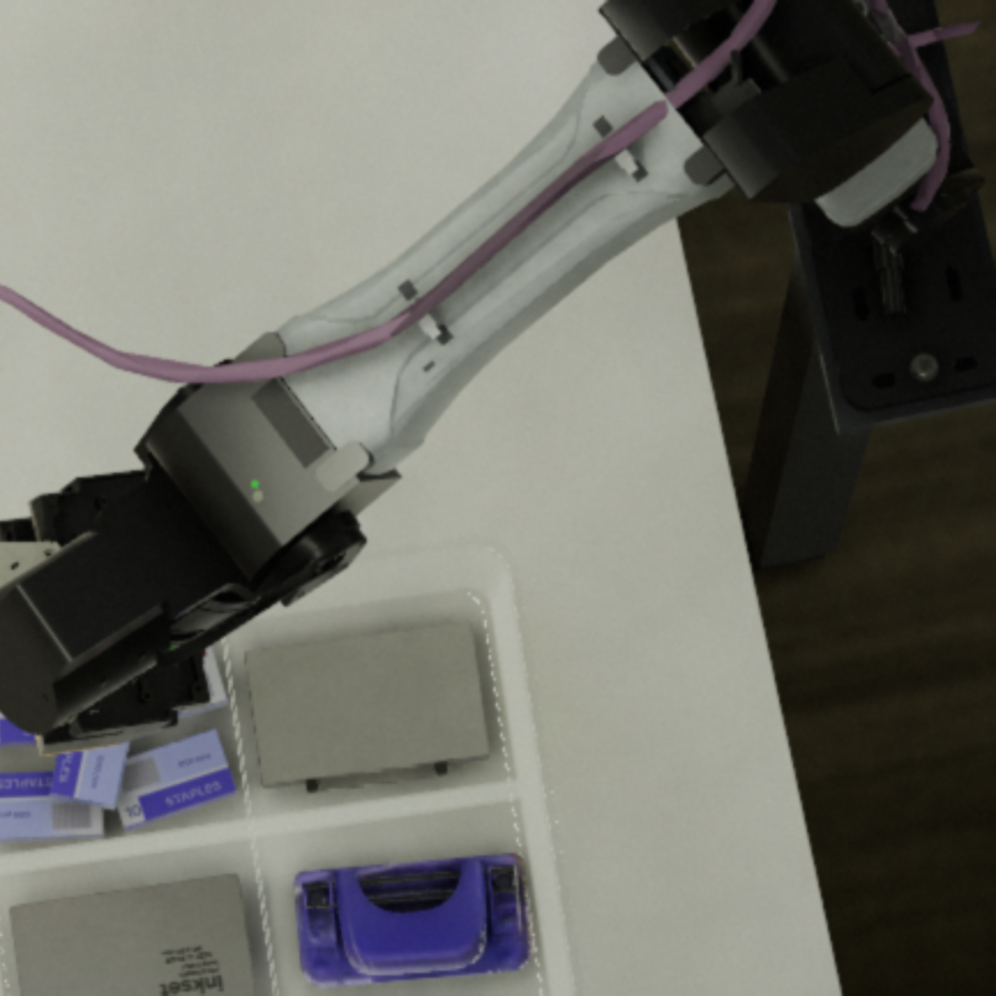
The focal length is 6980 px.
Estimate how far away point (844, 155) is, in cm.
258.3
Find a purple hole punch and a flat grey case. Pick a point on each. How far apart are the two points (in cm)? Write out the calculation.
Purple hole punch: pixel (379, 916), depth ~ 292.1 cm
Flat grey case: pixel (397, 736), depth ~ 295.2 cm
Offset in the image plane ~ 7.5 cm
Depth offset = 295.2 - 292.1 = 3.1 cm
Straight-line distance = sqrt(offset in the image plane**2 + depth offset**2) = sqrt(7.5**2 + 3.1**2) = 8.1 cm
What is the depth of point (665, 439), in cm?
298.5
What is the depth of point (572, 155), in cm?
255.1
